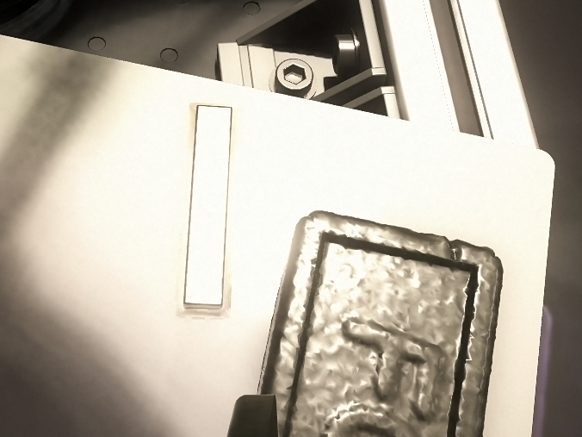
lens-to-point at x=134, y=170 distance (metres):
0.26
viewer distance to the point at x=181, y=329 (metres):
0.24
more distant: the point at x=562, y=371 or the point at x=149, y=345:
point at x=562, y=371
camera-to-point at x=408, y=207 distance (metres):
0.26
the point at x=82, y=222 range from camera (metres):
0.25
